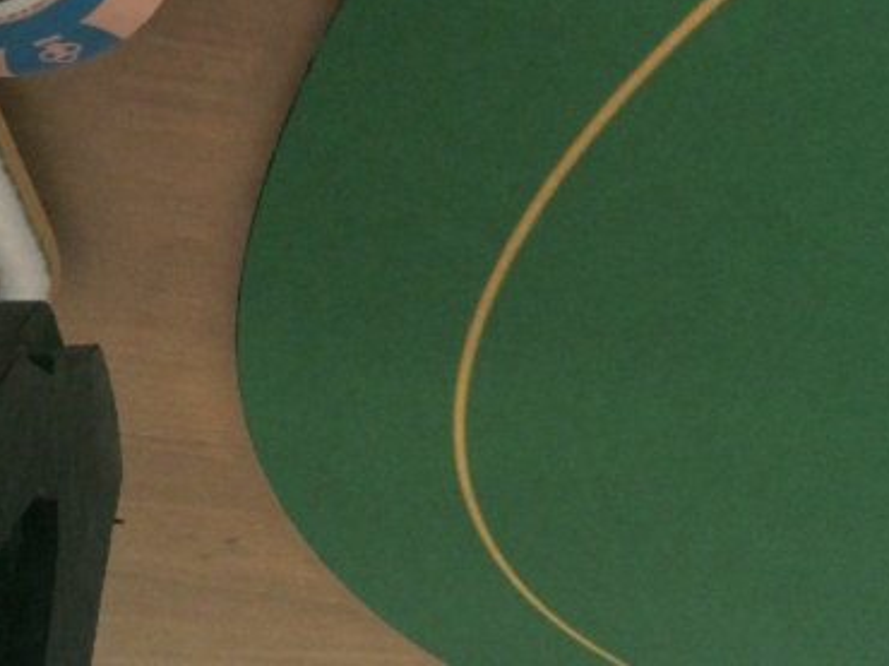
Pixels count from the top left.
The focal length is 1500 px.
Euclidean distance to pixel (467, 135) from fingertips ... 0.099m
